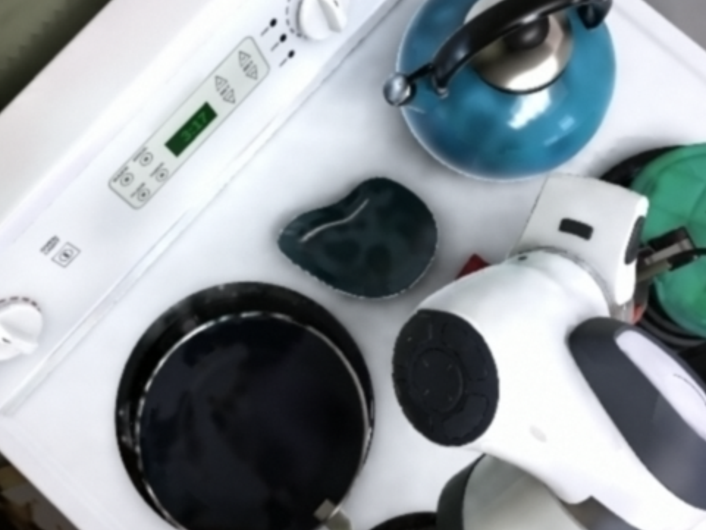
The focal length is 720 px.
Input: Find the depth of the stove knob at <317, 15>. Use inches. Roughly is fine. Write numbers in words.
Output: Twenty-one inches
Input: how far the stove knob at <317, 15> from the black frying pan at <267, 449>
Use inches. Roughly is fine. Write numbers in words.
Output: Fifteen inches
Input: Distance of the point at <648, 149> from the lens in inches? Roughly is fine. Write numbers in words.
Output: Twenty-eight inches
Input: What's the camera's distance to the black frying pan at <267, 449> in inches? Roughly is fine. Write numbers in words.
Output: Twenty-seven inches
Input: The point at <429, 527> and the point at <49, 526>: which of them is farther from the lens?
Output: The point at <49, 526>
Input: Estimate depth: the point at <703, 291>. Use inches. Roughly is fine. Write numbers in words.
Output: Twenty-five inches
Input: In this picture, how far from the camera is the point at <179, 55> in inches? Roughly is fine. Write numbers in words.
Output: Nineteen inches
